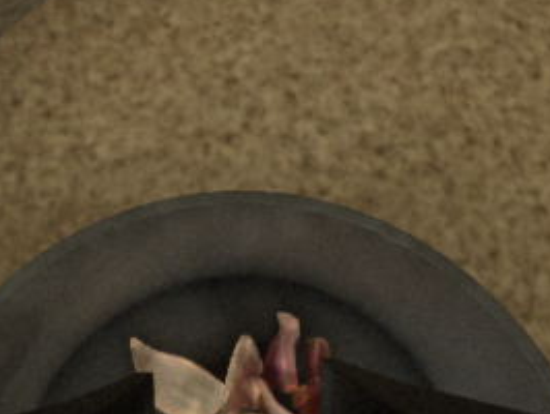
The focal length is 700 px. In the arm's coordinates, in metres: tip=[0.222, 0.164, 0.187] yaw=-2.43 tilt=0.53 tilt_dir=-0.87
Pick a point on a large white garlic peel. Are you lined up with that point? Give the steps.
Large white garlic peel: at (197, 386)
Going straight down, the gripper lands at: (239, 400)
Gap right in the image ≈ -0.013 m
Gap up in the image ≈ 0.005 m
Image right, in the arm's axes = (cos(yaw), sin(yaw)) = (cos(-2.43), sin(-2.43)) = (-0.757, -0.653)
Image up, in the arm's axes = (-sin(yaw), cos(yaw)) = (0.653, -0.757)
Move = gap right × image right + gap up × image up = -0.013 × (-0.757, -0.653) + 0.005 × (0.653, -0.757) = (0.013, 0.005) m
Target = tip + move = (0.222, 0.164) + (0.013, 0.005) = (0.235, 0.169) m
Length of the move = √(0.013² + 0.005²) = 0.014 m
Lined up (within 0.02 m)? 0.014 < 0.02, so yes
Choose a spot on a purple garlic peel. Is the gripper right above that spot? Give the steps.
Purple garlic peel: at (276, 367)
Going straight down, the gripper lands at: (239, 400)
Gap right in the image ≈ 0.013 m
Gap up in the image ≈ 0.011 m
Image right, in the arm's axes = (cos(yaw), sin(yaw)) = (cos(-2.43), sin(-2.43)) = (-0.757, -0.653)
Image up, in the arm's axes = (-sin(yaw), cos(yaw)) = (0.653, -0.757)
Move = gap right × image right + gap up × image up = 0.013 × (-0.757, -0.653) + 0.011 × (0.653, -0.757) = (-0.003, -0.017) m
Target = tip + move = (0.222, 0.164) + (-0.003, -0.017) = (0.219, 0.147) m
Length of the move = √((-0.003)² + (-0.017)²) = 0.017 m
Lined up (within 0.02 m)? 0.017 < 0.02, so yes
